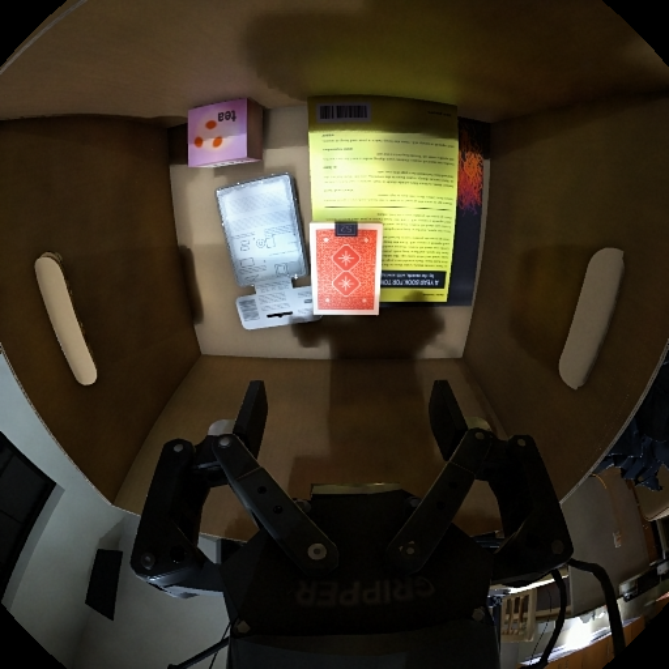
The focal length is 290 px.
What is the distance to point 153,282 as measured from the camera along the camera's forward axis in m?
0.28

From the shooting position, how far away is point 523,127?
0.610 feet

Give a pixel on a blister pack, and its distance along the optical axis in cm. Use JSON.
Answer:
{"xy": [267, 239], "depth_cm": 30.0}

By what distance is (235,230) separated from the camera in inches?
11.55

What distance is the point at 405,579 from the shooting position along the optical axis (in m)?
0.06

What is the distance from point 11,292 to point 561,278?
1.288ft

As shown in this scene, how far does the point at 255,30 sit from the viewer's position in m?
0.09

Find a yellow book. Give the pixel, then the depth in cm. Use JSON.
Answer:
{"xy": [416, 208], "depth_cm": 25.7}

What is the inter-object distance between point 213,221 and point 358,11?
281 mm

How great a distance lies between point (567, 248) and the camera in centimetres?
17.0

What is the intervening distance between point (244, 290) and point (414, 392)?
239 mm

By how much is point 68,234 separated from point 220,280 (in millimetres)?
203

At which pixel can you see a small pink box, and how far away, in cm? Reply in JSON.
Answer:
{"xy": [241, 119], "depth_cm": 20.7}

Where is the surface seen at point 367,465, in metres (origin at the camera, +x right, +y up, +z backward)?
(0.030, -0.118, -0.245)

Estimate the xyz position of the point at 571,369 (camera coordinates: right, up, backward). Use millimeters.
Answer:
(172, -25, -164)

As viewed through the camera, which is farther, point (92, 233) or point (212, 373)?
point (212, 373)

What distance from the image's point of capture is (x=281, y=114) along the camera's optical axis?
0.816 ft

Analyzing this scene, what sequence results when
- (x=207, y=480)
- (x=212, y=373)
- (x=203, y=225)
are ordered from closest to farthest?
1. (x=207, y=480)
2. (x=203, y=225)
3. (x=212, y=373)

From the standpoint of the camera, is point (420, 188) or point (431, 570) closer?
point (431, 570)

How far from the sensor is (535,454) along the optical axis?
9.2 cm
